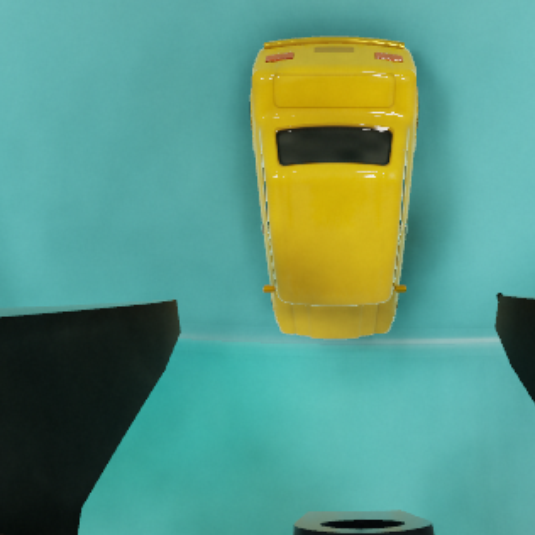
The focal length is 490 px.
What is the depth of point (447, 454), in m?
0.171
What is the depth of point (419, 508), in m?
0.156
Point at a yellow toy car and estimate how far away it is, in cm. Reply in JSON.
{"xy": [319, 219], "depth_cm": 11.7}
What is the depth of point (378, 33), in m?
0.125
